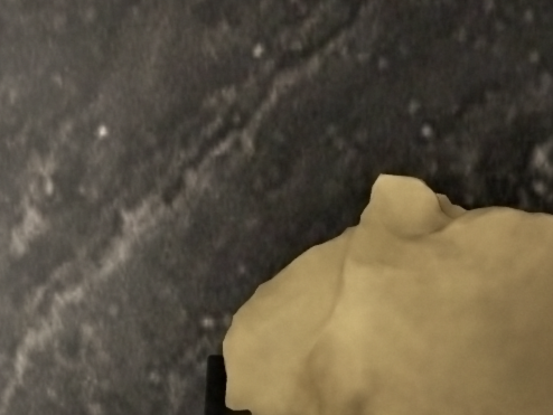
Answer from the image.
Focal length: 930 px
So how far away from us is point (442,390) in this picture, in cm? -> 14.0 cm
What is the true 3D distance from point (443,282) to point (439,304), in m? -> 0.004 m
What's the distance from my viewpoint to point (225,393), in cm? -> 14.6 cm
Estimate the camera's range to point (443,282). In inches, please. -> 5.6 in
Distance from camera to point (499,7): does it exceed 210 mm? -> No
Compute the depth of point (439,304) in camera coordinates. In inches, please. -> 5.6 in
